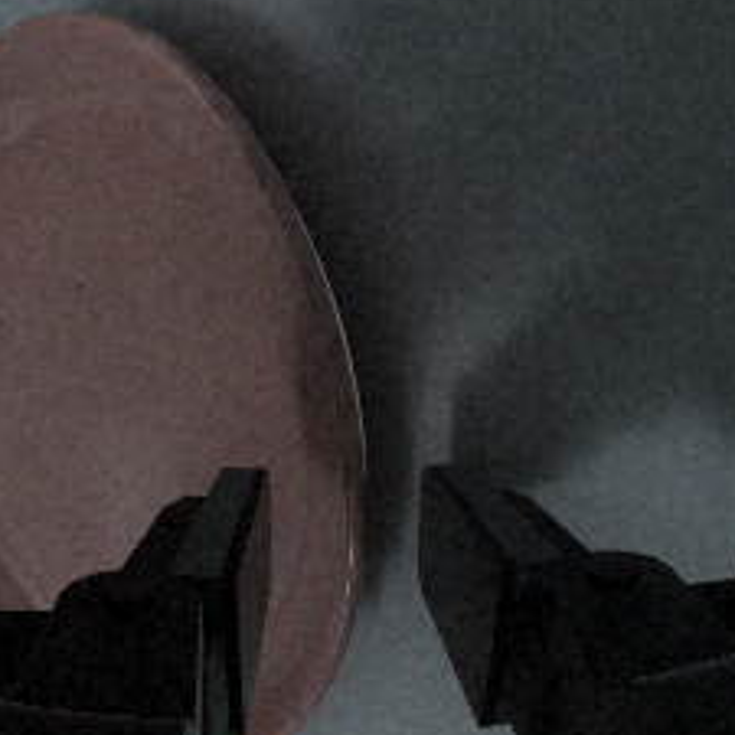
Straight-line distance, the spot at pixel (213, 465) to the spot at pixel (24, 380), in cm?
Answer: ~7.5 cm
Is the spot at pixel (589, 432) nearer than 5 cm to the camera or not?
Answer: no
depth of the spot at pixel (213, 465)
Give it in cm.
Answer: ~12.7 cm
